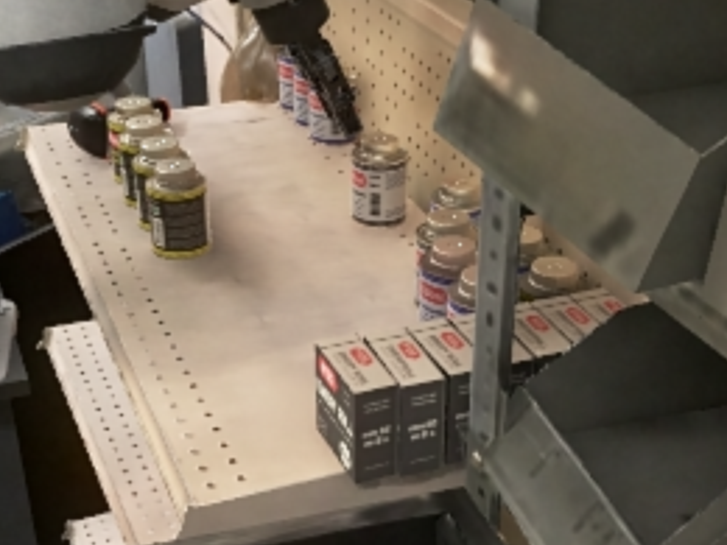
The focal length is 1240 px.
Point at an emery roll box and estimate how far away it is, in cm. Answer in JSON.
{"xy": [359, 378], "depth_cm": 98.1}
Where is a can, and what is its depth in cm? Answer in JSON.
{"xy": [381, 157], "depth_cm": 139.4}
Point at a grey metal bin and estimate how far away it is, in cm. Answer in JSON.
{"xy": [622, 79], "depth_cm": 88.5}
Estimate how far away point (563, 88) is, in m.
0.701
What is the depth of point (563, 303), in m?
1.094
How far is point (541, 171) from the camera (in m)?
0.720
